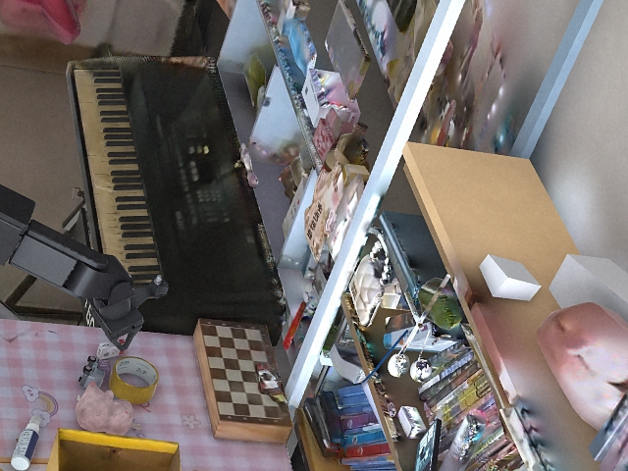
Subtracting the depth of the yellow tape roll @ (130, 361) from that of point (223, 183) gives 0.49 m.
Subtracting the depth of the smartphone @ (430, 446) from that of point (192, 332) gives 0.65 m.
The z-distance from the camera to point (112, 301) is 2.67 m.
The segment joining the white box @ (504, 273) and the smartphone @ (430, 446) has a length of 0.32 m.
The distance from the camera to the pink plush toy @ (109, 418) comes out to 2.66 m.
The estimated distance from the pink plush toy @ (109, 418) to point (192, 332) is 0.39 m.
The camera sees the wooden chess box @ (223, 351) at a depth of 2.91 m.
